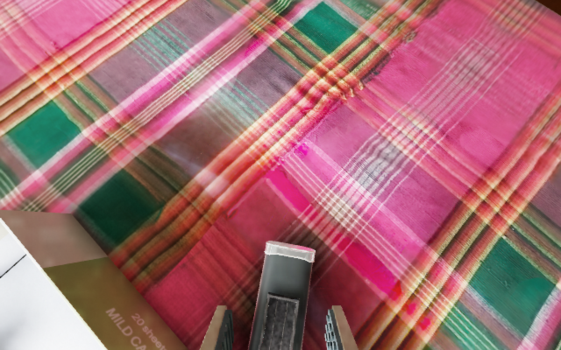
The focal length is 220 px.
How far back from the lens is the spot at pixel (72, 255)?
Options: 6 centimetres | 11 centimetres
11 centimetres
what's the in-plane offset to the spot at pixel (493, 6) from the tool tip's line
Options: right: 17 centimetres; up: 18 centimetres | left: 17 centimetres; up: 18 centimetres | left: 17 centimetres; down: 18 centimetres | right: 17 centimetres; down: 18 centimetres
right: 17 centimetres; up: 18 centimetres
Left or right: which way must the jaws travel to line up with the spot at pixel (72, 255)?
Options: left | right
left
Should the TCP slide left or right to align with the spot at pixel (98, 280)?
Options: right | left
left
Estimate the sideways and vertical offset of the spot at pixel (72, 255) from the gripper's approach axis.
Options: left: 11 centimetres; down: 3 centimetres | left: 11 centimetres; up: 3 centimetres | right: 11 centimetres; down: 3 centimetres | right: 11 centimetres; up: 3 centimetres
left: 11 centimetres; up: 3 centimetres
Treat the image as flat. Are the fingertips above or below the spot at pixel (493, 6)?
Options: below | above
below
